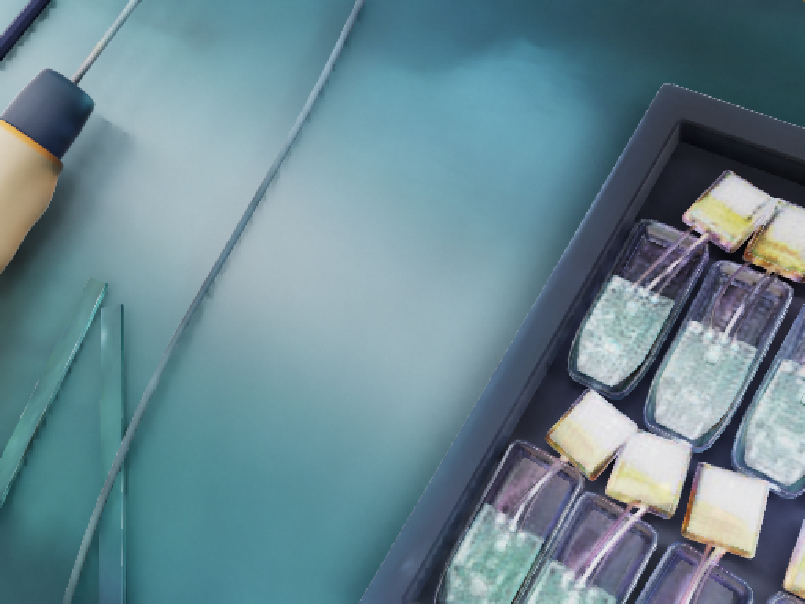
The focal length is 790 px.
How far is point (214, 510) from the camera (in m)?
0.23
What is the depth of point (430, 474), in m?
0.22
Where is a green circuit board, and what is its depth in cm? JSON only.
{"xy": [617, 313], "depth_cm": 19.8}
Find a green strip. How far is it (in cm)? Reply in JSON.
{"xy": [13, 461], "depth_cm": 25.7}
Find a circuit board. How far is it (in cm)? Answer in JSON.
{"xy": [587, 573], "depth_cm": 17.7}
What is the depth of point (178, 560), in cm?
23.0
